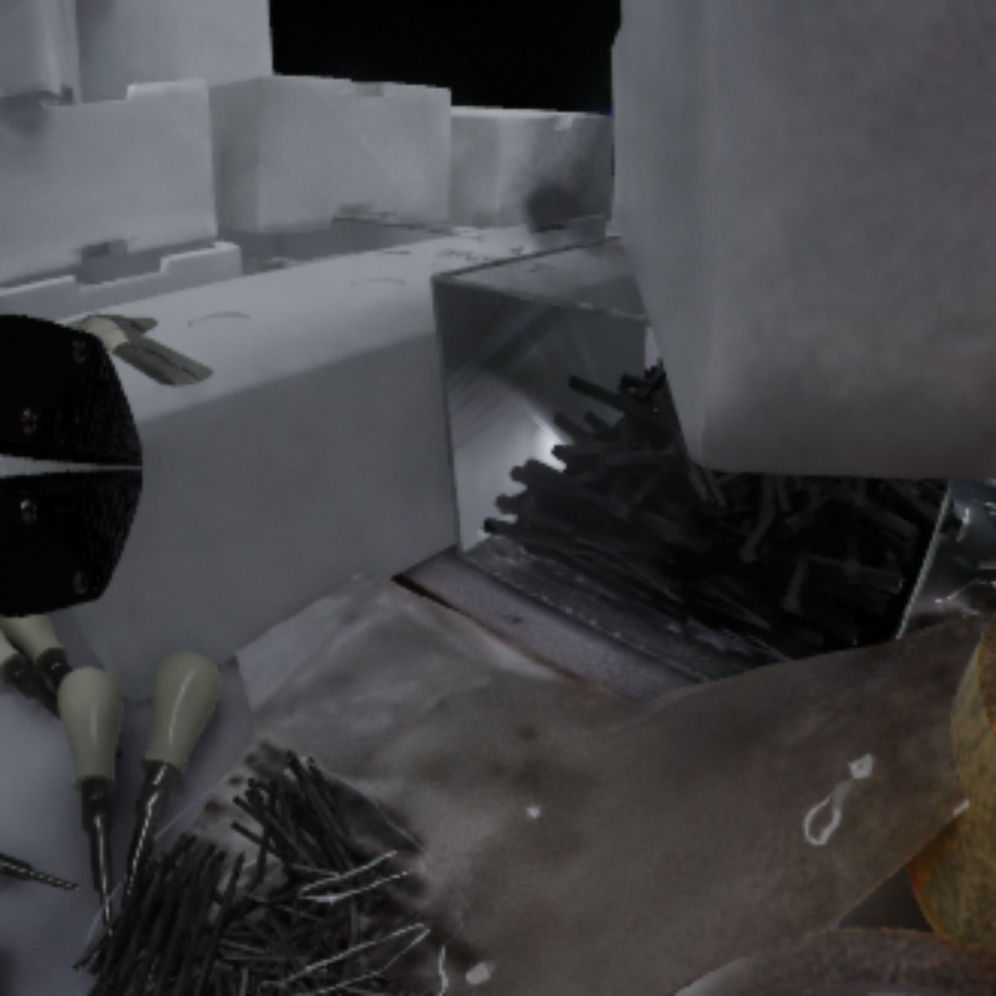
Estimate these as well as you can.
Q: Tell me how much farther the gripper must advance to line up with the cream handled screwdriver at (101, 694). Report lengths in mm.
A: roughly 26 millimeters
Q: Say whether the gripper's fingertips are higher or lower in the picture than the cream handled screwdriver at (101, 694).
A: higher
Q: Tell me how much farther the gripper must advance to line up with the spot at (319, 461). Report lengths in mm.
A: roughly 76 millimeters
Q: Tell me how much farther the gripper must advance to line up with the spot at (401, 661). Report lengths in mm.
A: roughly 59 millimeters
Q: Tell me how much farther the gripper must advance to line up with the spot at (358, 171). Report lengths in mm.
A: roughly 281 millimeters
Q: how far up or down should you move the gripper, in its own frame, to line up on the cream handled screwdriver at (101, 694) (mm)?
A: down 77 millimeters
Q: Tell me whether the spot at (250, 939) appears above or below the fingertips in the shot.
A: below
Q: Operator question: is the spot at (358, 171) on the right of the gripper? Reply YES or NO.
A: YES
